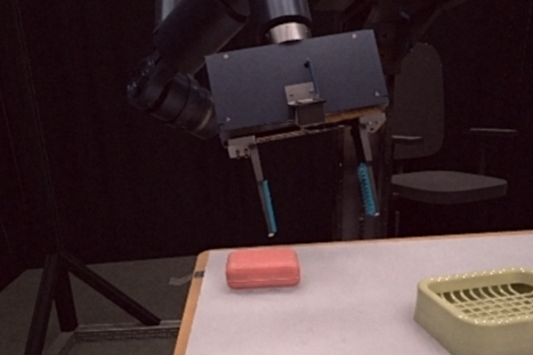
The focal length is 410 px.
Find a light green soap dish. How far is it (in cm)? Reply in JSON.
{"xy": [517, 335], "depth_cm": 29.7}
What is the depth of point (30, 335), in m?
1.302
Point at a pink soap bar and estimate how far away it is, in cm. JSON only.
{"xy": [282, 269], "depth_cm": 42.2}
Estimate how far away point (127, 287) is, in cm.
203.2
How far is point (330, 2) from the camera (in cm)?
78.4
